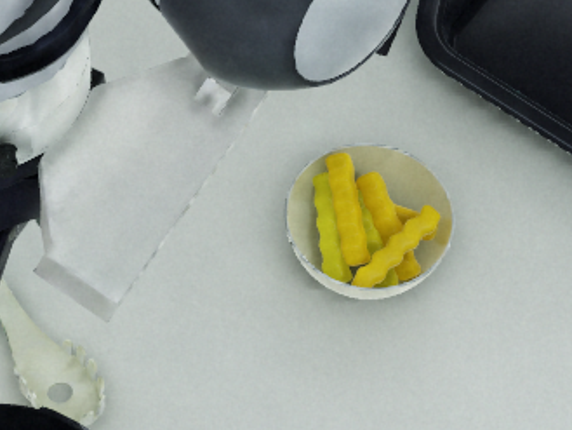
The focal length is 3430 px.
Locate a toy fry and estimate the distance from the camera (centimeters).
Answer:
(353, 211), 166.3 centimeters

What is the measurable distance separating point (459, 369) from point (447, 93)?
0.521 feet

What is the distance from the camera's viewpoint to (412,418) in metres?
1.648

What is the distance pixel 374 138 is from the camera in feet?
5.667

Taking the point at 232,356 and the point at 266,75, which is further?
the point at 232,356

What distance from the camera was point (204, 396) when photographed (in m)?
1.646

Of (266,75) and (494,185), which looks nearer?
(266,75)

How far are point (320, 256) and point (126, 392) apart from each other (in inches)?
4.75

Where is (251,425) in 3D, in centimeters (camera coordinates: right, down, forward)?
(-1.7, 10.1, 163.9)

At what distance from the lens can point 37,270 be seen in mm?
1338

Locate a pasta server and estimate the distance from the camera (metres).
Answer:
(33, 368), 1.642 metres

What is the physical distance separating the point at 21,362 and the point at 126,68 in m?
0.180

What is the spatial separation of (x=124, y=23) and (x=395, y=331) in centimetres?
22.1

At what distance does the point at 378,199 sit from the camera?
5.468 feet

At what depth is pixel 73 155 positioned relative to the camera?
1.352m

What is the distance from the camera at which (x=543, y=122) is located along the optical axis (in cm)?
170.5

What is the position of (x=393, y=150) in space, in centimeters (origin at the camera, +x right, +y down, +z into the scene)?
(5.3, -3.1, 168.0)

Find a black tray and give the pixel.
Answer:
[524,9]

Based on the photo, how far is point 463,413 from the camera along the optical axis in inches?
65.03
